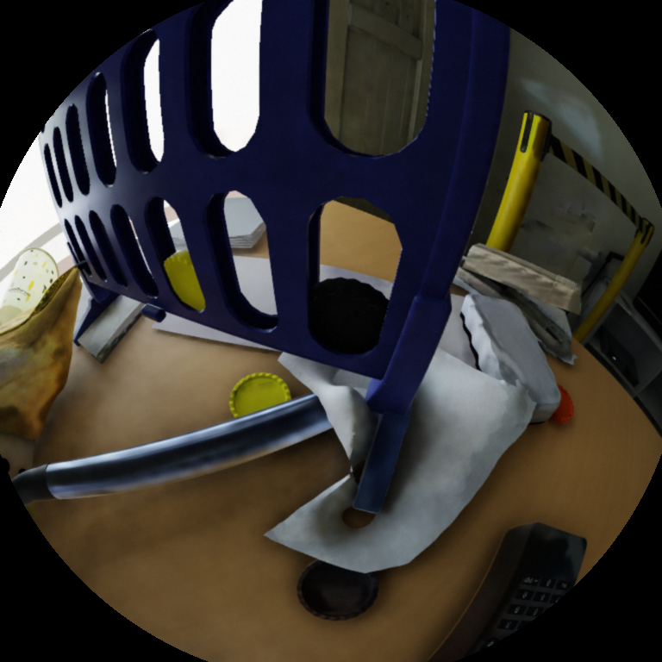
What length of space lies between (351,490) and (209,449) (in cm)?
5.9

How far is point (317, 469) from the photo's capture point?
0.102 meters

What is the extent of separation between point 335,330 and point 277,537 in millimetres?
87

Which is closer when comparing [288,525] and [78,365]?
[288,525]

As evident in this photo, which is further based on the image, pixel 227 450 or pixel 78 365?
pixel 78 365

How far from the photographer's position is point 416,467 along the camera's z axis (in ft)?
0.318

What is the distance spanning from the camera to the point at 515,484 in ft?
0.292

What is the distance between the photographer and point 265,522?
0.082 meters

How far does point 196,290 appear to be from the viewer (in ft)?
0.300

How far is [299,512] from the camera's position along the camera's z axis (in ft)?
0.244

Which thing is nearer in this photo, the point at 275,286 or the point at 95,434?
the point at 275,286

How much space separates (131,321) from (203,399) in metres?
0.116

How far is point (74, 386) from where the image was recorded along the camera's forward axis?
11.1cm

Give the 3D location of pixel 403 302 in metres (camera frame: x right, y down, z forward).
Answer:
(0.019, -0.007, 0.061)

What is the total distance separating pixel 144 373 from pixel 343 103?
67.7 centimetres

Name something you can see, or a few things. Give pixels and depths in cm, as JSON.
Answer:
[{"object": "barrier post", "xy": [517, 202], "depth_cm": 35.2}]

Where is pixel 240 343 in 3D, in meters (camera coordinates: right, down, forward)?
(-0.059, 0.008, 0.150)

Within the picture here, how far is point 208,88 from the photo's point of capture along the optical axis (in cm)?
3.7
